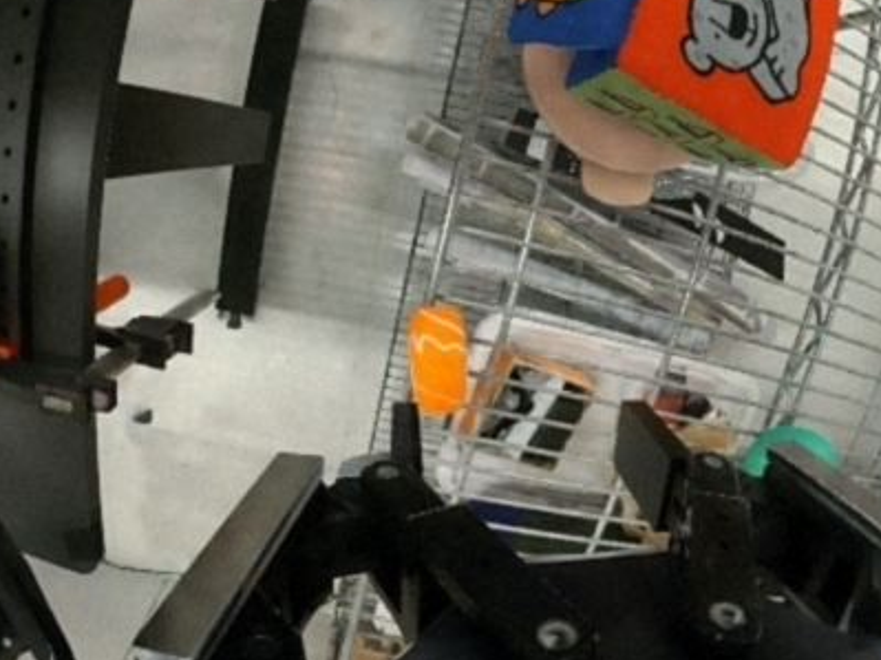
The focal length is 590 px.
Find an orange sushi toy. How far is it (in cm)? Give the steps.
Location: (431, 367)
Endpoints: (435, 307), (442, 414)
Size in the image = sqrt((442 - 435)^2 + (414 - 307)^2) = 107 px
Actual size ≈ 5.9 cm
Depth = focal length * actual size / size in the image = 590 * 5.9 / 107 = 32.5 cm
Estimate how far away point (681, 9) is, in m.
0.154
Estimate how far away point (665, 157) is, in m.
0.259
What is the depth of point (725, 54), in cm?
15.7
